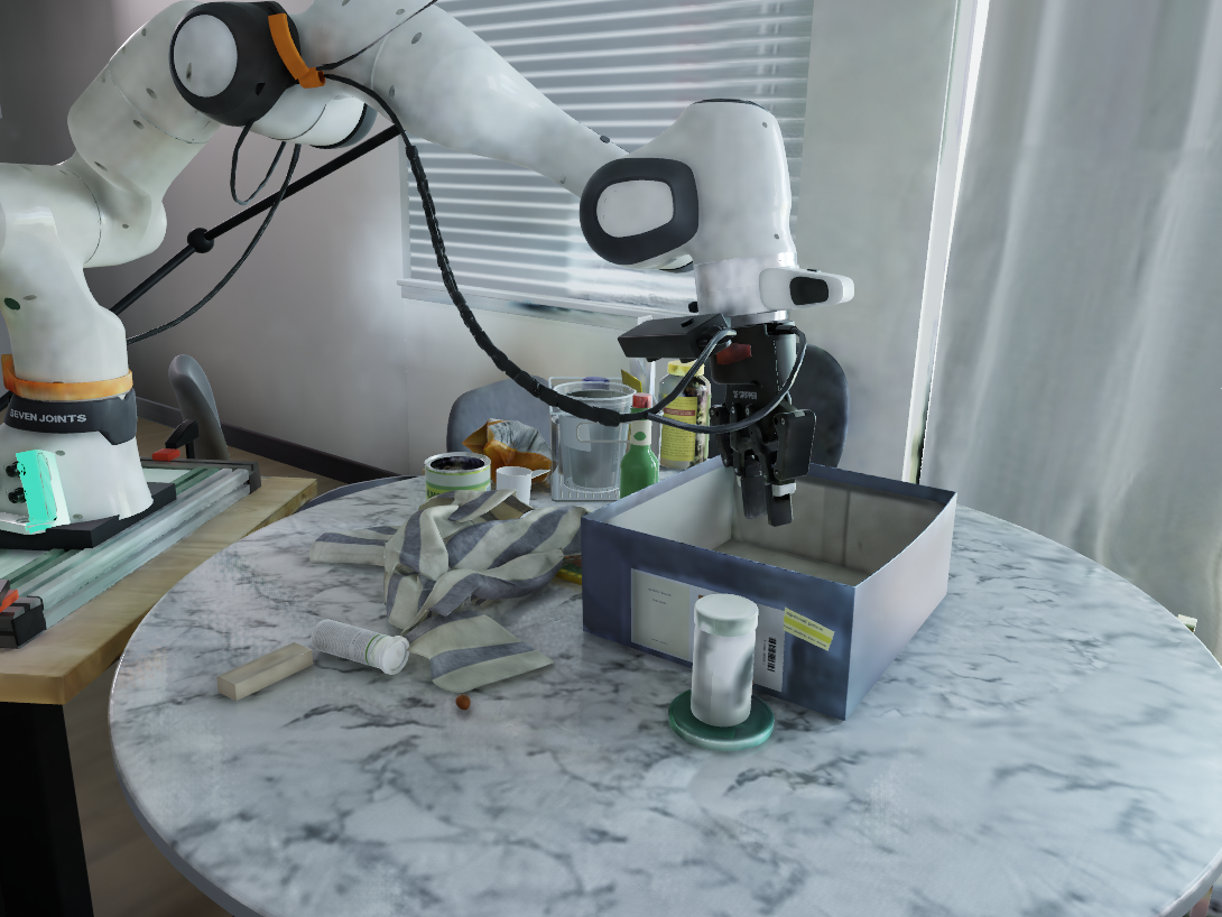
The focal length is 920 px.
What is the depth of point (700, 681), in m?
0.720
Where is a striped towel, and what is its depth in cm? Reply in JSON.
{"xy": [434, 604], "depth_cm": 83.9}
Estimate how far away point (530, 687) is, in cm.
78.3
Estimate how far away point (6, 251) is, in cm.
91.0
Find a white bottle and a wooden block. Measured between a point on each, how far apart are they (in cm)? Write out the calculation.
White bottle: pixel (725, 679), depth ≈ 71.0 cm
Wooden block: pixel (231, 682), depth ≈ 74.6 cm
Difference in the image plane ≈ 39.7 cm
Depth difference = 74.6 - 71.0 = 3.6 cm
Total distance = √(difference in the image plane² + depth difference²) = √(39.7² + 3.6²) = 39.9 cm
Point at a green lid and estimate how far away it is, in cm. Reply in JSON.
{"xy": [747, 735], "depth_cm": 71.5}
